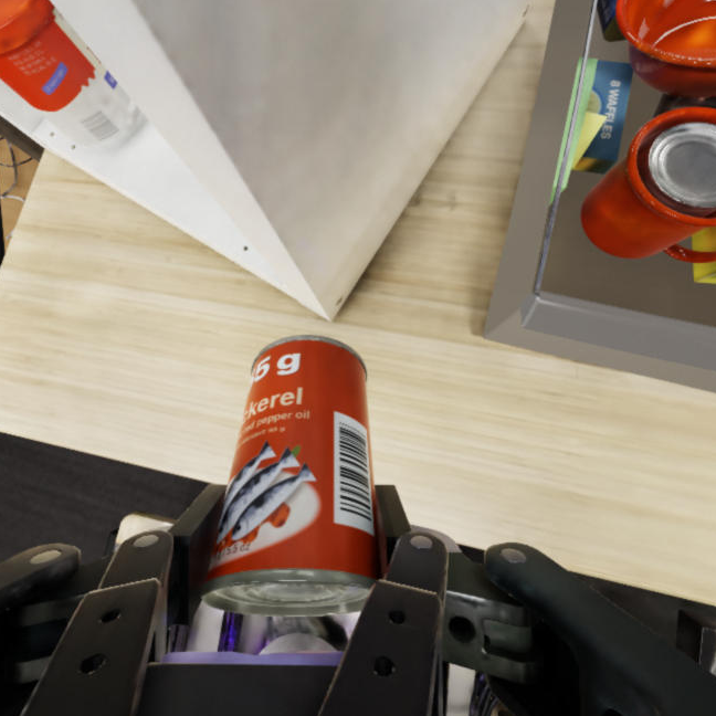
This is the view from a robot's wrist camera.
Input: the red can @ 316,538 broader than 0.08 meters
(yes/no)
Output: no
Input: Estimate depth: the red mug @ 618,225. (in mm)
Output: The camera is 278 millimeters from the red mug @ 618,225.
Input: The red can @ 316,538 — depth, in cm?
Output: Maybe 9.1 centimeters.
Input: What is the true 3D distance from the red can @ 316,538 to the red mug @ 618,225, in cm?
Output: Around 32.8 centimeters, point to point.
